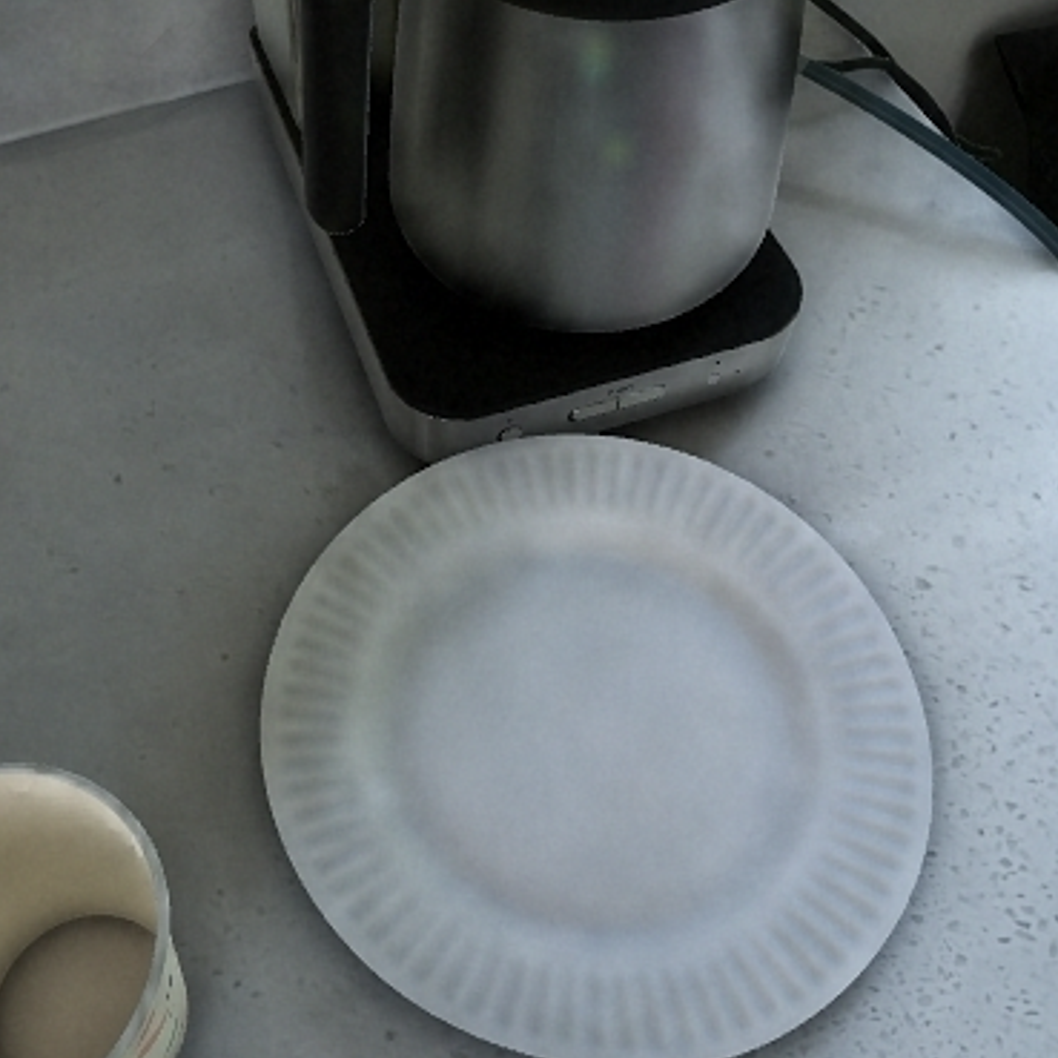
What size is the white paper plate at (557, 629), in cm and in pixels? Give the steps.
True size ≈ 22.7 cm
Edge pixels: (358, 514), (838, 994)
Size in pixels = √((838 - 358)² + (994 - 514)²) = 679 px
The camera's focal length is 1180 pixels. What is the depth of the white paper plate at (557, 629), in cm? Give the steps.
Depth = focal length × true size / size in pixels = 1180 × 22.7 / 679 = 39.4 cm
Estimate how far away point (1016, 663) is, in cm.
42.8
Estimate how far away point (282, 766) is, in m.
0.399
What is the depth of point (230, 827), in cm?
40.3
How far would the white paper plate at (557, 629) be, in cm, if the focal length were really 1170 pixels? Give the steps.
Depth = focal length × true size / size in pixels = 1170 × 22.7 / 679 = 39.1 cm
